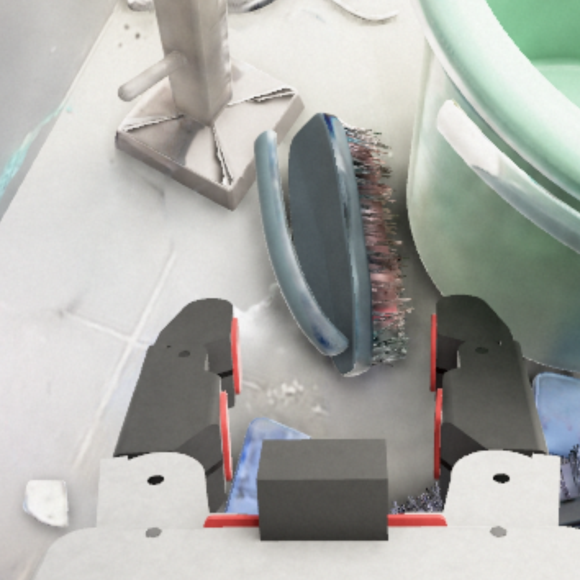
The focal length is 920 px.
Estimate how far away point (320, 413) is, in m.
0.56
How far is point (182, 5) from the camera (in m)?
0.47
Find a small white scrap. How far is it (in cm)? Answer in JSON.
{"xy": [51, 498], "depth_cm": 52.7}
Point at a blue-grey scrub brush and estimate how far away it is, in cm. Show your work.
Pixel: (366, 321)
Endpoints: (311, 116), (360, 373)
Span in the image = √((360 - 311)² + (373 - 116)²) = 262 px
Actual span ≈ 16.7 cm
Distance from the camera = focal length × actual span / span in the image = 920 × 16.7 / 262 = 58.6 cm
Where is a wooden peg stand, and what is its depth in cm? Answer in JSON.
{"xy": [203, 113], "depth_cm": 58.4}
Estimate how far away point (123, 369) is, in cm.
56.2
